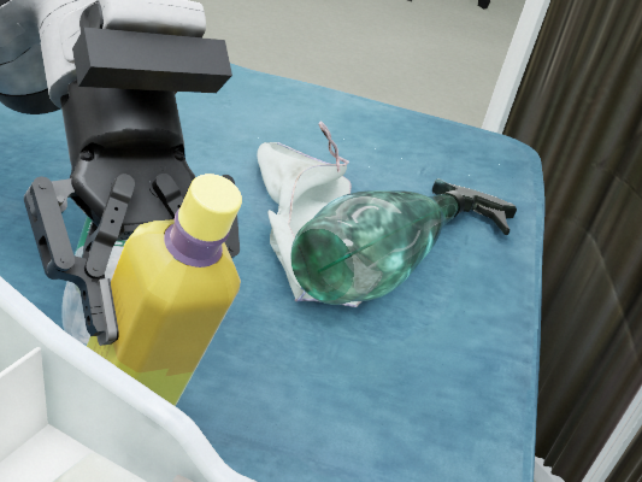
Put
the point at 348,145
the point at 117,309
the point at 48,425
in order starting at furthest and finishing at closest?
the point at 348,145
the point at 117,309
the point at 48,425

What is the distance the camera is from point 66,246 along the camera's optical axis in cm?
50.3

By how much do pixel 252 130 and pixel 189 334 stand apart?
535 millimetres

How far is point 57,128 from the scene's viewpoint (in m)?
0.930

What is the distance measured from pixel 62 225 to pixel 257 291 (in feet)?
0.895

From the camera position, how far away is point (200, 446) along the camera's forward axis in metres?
0.317

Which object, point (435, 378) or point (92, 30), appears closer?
point (92, 30)

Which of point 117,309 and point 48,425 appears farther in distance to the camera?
point 117,309

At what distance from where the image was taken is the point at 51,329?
334mm

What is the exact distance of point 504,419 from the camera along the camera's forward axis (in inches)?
26.38

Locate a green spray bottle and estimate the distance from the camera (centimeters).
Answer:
[393, 234], 70.2 centimeters

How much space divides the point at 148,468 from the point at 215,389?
31.4cm

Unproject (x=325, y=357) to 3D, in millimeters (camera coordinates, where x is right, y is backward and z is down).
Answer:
(4, -697, 97)

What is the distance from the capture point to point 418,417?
0.657 metres

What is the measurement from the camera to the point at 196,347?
1.688ft

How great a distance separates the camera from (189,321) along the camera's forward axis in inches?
19.11

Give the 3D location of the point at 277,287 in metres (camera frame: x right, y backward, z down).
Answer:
(-0.040, -0.763, 0.043)

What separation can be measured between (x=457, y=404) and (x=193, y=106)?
531 millimetres
